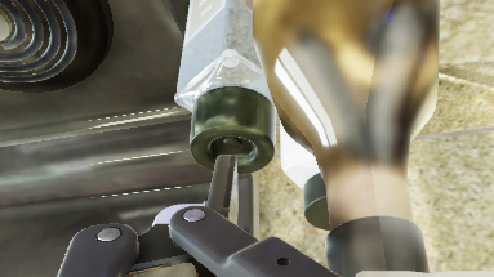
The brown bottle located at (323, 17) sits 2.1 in from the gripper's fingertips.
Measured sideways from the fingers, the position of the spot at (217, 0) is 2.6 in left.
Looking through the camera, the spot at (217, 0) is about 12.6 in away.
